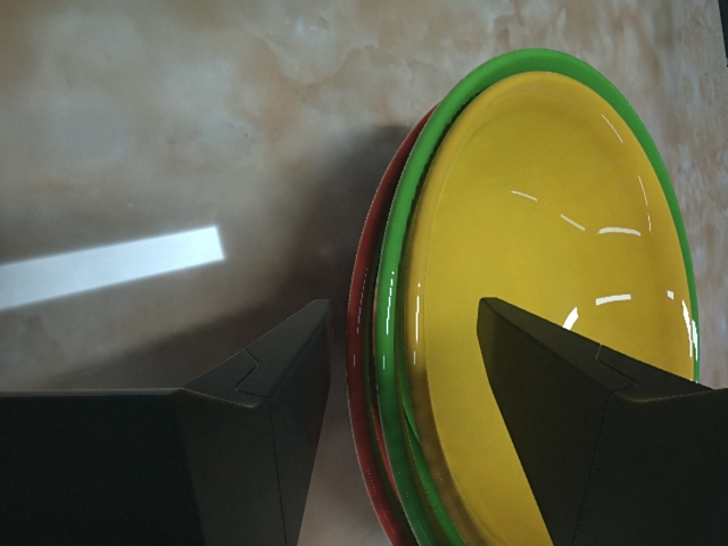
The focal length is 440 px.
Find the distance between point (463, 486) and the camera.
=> 0.125 metres
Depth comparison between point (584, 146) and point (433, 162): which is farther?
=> Point (584, 146)
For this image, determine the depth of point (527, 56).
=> 0.124 metres
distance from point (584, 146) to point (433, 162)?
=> 0.088 metres
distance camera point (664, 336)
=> 0.172 metres
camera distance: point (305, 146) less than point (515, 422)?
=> No
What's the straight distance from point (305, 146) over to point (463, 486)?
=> 0.121 metres
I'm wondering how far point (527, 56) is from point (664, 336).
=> 0.121 metres
